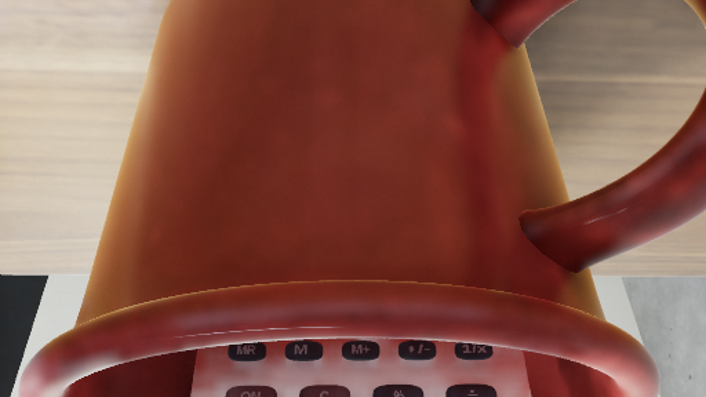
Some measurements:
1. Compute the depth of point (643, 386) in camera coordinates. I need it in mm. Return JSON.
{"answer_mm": 67}
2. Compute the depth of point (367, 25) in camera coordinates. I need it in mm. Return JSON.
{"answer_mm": 79}
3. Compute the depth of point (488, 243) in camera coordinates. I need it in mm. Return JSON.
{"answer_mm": 63}
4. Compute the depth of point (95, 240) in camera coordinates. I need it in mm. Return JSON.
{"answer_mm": 195}
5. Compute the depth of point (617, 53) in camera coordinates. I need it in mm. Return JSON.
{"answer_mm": 129}
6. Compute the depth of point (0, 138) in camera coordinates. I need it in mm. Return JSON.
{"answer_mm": 150}
